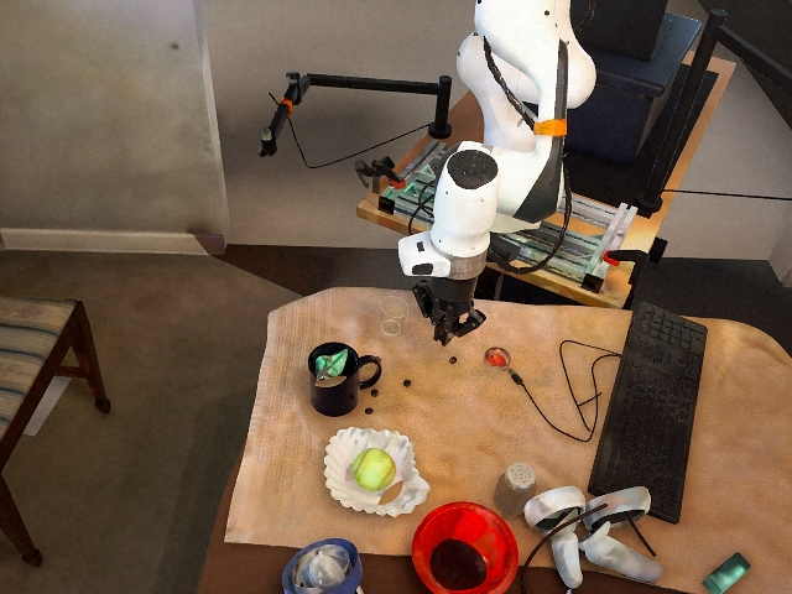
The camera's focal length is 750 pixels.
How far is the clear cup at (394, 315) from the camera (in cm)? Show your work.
Actual size ≈ 6.9 cm
Edges: (394, 297), (394, 335)
Apparent size = 335 - 297 = 38 px
Distance = focal length × actual size / apparent size = 750 × 6.9 / 38 = 136.2 cm
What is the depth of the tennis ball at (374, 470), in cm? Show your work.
Actual size ≈ 6.2 cm
Edges: (374, 447), (374, 491)
Apparent size = 491 - 447 = 44 px
Distance = focal length × actual size / apparent size = 750 × 6.2 / 44 = 105.7 cm
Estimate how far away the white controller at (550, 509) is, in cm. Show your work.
Actual size ≈ 9.0 cm
Edges: (528, 523), (581, 491)
Apparent size = √((581 - 528)² + (523 - 491)²) = 62 px
Distance = focal length × actual size / apparent size = 750 × 9.0 / 62 = 108.9 cm
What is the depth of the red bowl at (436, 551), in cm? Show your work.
Actual size ≈ 14.4 cm
Edges: (412, 547), (516, 547)
Apparent size = 516 - 412 = 104 px
Distance = focal length × actual size / apparent size = 750 × 14.4 / 104 = 103.8 cm
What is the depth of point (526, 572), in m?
1.063
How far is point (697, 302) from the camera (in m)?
2.620
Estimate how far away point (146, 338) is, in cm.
235.3
